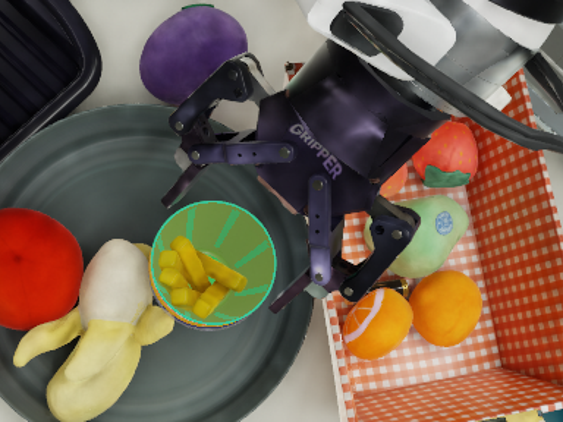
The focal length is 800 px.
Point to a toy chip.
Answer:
(213,293)

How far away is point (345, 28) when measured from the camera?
0.34 m

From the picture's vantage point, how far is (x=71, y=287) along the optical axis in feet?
1.75

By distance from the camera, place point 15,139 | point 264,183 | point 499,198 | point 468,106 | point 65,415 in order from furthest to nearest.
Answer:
1. point 499,198
2. point 15,139
3. point 65,415
4. point 264,183
5. point 468,106

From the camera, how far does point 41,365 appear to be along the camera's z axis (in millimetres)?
569

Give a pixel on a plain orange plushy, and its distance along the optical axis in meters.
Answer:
[439, 301], 0.593 meters

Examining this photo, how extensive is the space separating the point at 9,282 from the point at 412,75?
11.86 inches

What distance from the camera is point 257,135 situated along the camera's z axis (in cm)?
44.7

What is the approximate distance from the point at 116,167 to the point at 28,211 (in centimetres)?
9.4

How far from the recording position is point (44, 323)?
1.758 ft

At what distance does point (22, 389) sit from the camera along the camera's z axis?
0.56 metres

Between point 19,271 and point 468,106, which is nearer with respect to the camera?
point 468,106

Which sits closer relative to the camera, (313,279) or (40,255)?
(313,279)

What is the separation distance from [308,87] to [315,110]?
1.3 centimetres

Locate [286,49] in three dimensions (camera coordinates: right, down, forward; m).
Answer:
(0.004, -0.135, 0.670)

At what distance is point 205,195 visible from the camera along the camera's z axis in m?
0.62

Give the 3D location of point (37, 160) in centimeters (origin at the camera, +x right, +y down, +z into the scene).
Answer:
(-17.9, -3.7, 58.9)

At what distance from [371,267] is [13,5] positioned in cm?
37.1

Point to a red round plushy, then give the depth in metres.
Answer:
(27,290), 0.509 metres

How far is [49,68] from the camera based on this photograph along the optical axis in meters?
0.62
